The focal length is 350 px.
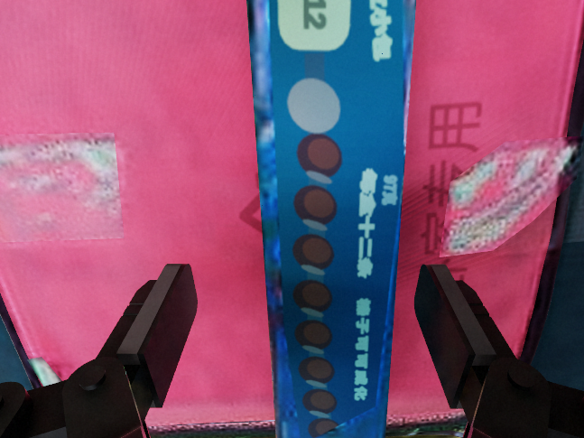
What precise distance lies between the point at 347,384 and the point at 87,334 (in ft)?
0.500

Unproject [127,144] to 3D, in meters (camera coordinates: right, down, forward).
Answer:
(-0.077, -0.035, 0.166)

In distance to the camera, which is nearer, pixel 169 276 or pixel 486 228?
pixel 169 276

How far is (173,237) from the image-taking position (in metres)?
0.183

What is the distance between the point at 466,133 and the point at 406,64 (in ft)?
0.230

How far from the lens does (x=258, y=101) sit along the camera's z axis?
110 millimetres

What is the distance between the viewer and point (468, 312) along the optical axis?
94mm

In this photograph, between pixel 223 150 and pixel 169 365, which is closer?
pixel 169 365

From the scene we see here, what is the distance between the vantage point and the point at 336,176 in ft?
0.385

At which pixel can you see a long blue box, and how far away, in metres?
(330,70), 0.105 metres

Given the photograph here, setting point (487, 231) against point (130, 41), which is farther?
point (487, 231)

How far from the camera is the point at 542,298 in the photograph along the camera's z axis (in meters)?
0.186

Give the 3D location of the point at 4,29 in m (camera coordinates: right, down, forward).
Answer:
(-0.122, -0.080, 0.150)

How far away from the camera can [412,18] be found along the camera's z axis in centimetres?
9.9

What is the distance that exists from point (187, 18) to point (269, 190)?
0.086m

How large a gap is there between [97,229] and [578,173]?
0.788ft

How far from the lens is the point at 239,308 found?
0.197 m

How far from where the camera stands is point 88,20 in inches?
5.80
